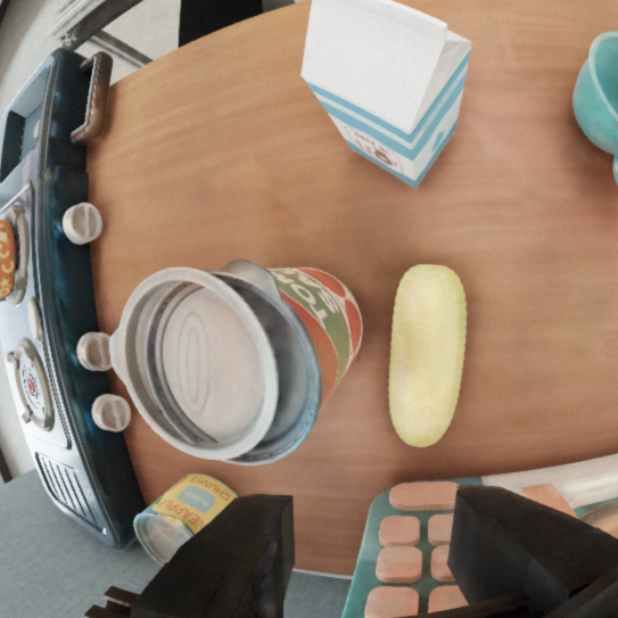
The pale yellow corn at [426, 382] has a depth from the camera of 5.2 inches.
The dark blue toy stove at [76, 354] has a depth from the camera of 8.0 inches.
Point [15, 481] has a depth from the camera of 12.3 inches.
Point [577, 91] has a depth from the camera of 4.0 inches.
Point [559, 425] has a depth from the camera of 5.7 inches.
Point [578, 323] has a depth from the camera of 5.3 inches.
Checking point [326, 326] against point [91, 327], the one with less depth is point [326, 326].
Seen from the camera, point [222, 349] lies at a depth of 4.1 inches.
